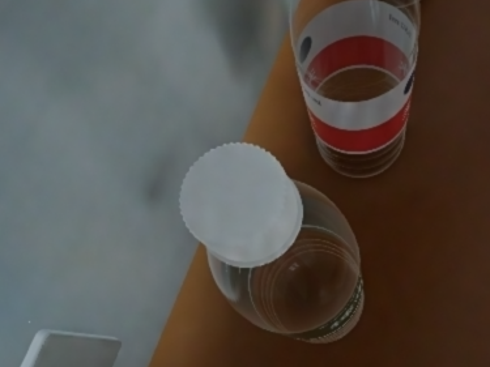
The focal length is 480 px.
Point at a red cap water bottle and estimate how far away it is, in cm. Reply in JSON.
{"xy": [348, 65], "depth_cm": 21.9}
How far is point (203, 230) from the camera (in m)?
0.126
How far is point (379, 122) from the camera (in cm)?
26.9
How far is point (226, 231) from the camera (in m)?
0.124
